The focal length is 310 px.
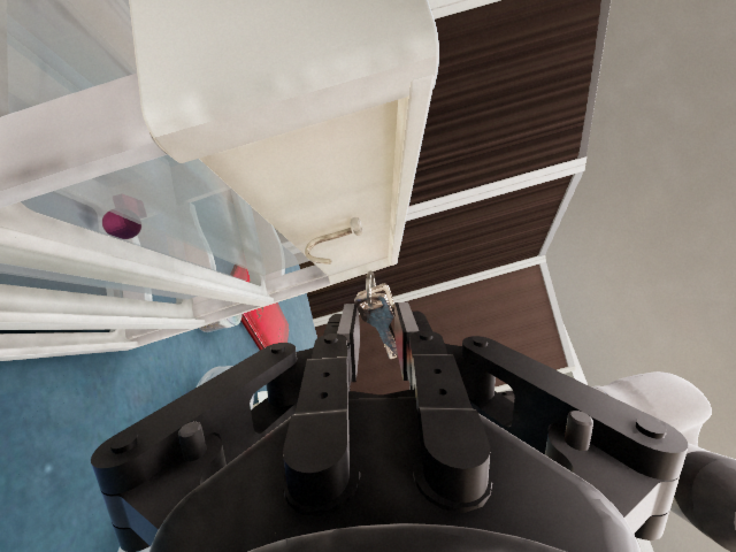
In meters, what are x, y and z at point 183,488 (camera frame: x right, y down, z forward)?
(-0.040, 0.046, 0.067)

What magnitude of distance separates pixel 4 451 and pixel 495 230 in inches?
50.11

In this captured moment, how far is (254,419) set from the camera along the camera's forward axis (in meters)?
0.105

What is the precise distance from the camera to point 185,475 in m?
0.071

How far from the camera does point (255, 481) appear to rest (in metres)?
0.061

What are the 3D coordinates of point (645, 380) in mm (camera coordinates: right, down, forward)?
(421, 158, 470)

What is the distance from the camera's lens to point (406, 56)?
6.1 cm

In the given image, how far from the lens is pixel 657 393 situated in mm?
448

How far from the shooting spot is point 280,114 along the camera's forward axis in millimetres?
63

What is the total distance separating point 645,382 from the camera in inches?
18.34

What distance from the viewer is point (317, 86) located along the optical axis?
0.201 ft

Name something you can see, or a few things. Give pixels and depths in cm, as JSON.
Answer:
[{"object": "keys", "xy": [378, 316], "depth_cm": 15.2}]

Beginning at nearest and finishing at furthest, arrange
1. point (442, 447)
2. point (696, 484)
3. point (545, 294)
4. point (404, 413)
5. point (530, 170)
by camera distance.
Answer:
point (442, 447) < point (404, 413) < point (696, 484) < point (530, 170) < point (545, 294)

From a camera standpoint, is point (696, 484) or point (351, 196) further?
point (696, 484)

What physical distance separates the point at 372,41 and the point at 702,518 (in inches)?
23.37

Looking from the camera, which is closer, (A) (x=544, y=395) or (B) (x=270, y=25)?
(B) (x=270, y=25)

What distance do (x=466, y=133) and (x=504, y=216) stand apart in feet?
1.229
